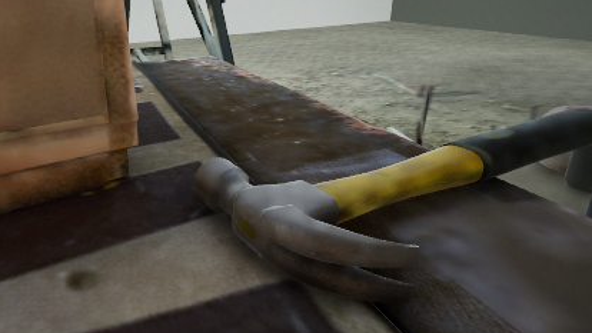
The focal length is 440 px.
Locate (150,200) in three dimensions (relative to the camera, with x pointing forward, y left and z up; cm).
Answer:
(19.5, 6.8, -1.6)

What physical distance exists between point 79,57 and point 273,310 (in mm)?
130

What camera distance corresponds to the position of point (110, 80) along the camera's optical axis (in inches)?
7.40

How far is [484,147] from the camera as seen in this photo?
0.783 ft

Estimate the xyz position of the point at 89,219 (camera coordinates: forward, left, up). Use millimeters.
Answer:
(176, 89, -23)

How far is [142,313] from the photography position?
0.132 m

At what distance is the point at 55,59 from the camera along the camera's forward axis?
0.549 ft

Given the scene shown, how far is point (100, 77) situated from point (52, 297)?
97 millimetres

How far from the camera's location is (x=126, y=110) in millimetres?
198

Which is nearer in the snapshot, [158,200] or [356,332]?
[356,332]

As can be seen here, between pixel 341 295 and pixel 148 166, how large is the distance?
5.04 inches

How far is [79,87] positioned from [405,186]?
0.148m

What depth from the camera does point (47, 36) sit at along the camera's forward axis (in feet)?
0.533

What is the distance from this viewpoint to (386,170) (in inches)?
8.15

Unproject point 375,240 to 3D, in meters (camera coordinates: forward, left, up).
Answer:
(0.143, -0.022, -0.022)

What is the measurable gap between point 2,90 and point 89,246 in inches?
2.91

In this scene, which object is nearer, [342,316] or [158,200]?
[342,316]

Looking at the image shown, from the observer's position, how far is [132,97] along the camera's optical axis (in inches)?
7.78

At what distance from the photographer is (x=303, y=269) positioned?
0.149m

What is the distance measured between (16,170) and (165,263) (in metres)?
0.085
